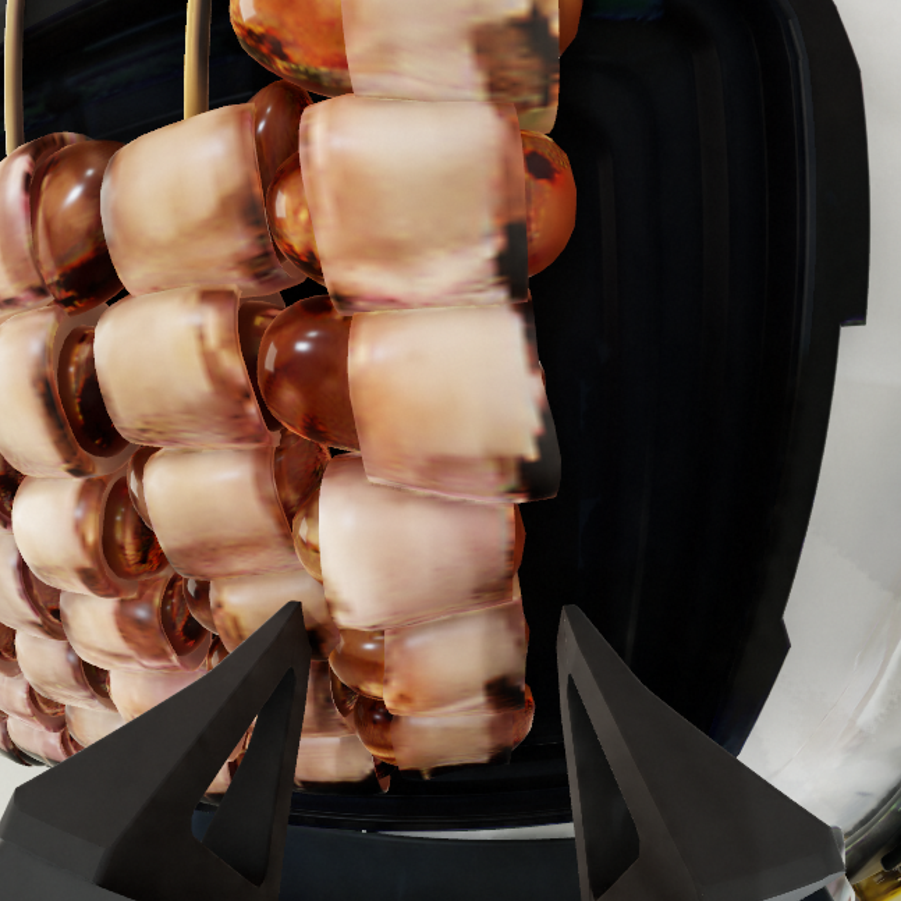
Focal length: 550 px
Tell me how to nudge the arm so it's aiming right at the surface at (612, 132). [mm] right by 37 millimetres; up by 100 millimetres
wrist cam says up or down from the tool axis for the surface at (144, 42)? up
How far laterally do the gripper fingers have to travel to be aligned with the surface at (144, 42) in mm? left by 63 millimetres
How far ahead along the tool axis is the surface at (144, 42) from the TCP in mm? 31 millimetres
how far forward must the claw go to be level with the surface at (612, 132)
[mm] 34 millimetres
